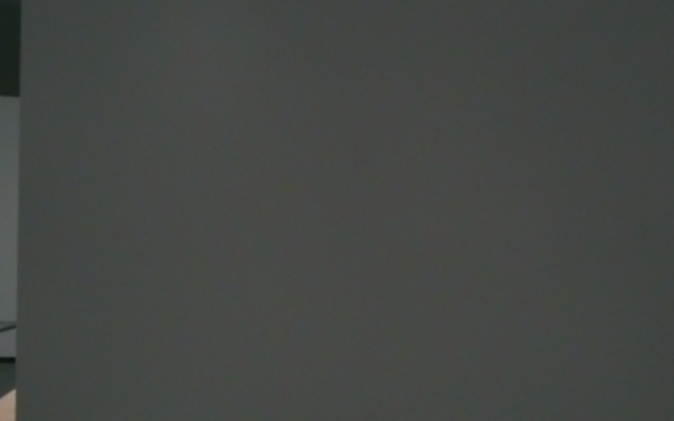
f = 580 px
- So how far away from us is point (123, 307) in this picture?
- 0.445 meters
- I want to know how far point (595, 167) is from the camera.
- 0.533 meters
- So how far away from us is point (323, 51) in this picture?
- 0.494 meters
